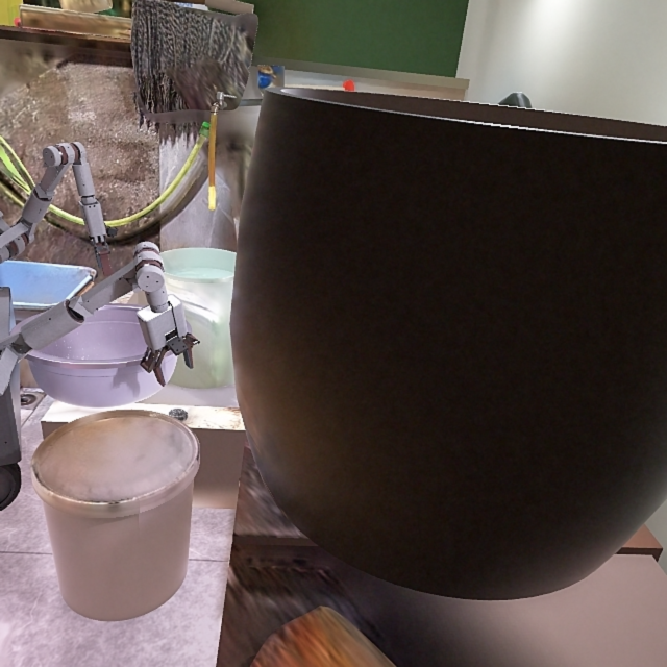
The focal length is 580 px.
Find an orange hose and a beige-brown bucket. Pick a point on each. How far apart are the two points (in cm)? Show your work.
Orange hose: at (212, 189), depth ≈ 182.4 cm
Beige-brown bucket: at (109, 468), depth ≈ 108.0 cm
Difference in the image plane ≈ 71.0 cm
Depth difference = 182.4 − 108.0 = 74.4 cm
Distance = √(difference in the image plane² + depth difference²) = √(71.0² + 74.4²) = 102.8 cm
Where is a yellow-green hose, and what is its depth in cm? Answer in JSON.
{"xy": [130, 218], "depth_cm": 198.1}
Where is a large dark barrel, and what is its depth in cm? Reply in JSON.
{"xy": [446, 406], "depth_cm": 53.9}
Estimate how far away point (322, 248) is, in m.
0.558
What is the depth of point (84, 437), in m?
1.158
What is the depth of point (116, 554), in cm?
104.9
